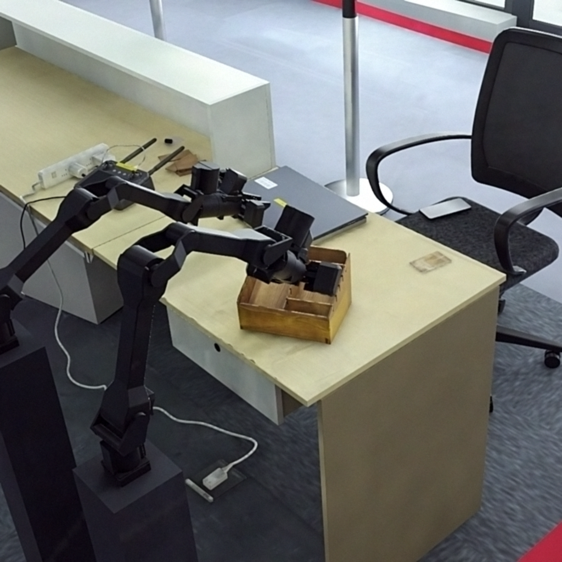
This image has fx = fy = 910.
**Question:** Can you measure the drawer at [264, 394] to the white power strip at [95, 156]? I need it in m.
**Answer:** About 1.08 m

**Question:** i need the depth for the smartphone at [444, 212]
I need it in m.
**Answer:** About 2.83 m

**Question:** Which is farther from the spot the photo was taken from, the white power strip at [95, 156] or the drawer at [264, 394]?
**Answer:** The white power strip

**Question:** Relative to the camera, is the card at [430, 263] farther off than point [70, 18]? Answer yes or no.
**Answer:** No

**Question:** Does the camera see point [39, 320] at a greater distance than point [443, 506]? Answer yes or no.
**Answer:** Yes

